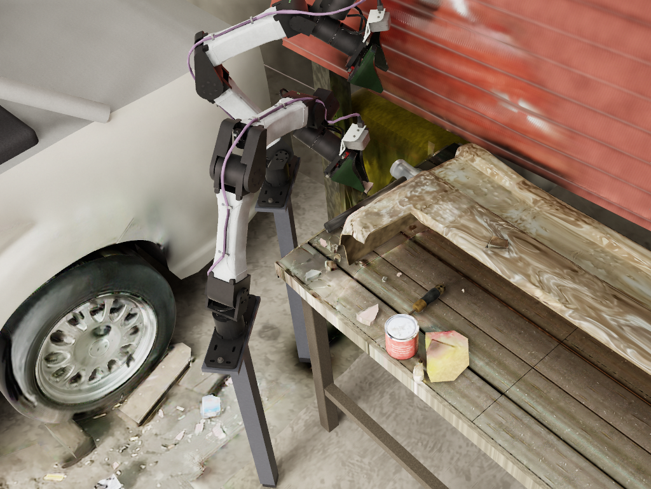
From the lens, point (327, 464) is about 2.2m away.
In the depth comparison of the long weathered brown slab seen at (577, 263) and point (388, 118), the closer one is the long weathered brown slab seen at (577, 263).
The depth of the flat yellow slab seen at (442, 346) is 1.6m.
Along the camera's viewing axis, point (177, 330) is 2.7m out.
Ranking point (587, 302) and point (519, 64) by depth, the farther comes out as point (519, 64).
